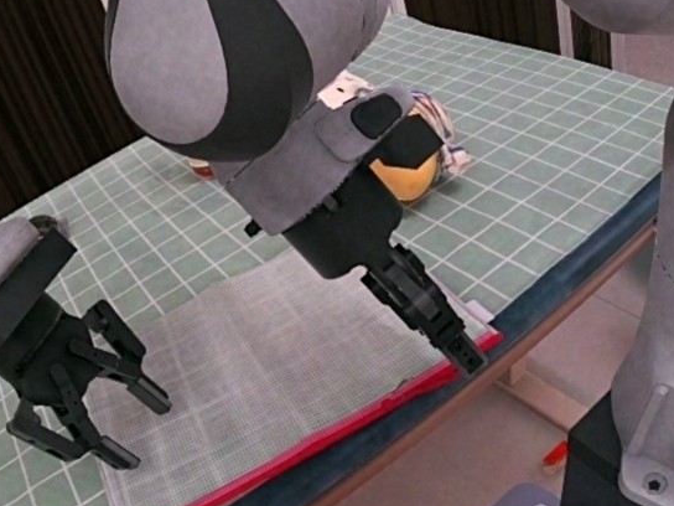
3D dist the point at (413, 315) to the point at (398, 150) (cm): 10.1
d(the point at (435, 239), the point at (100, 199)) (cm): 51.4
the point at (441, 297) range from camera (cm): 37.9
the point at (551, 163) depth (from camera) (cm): 67.4
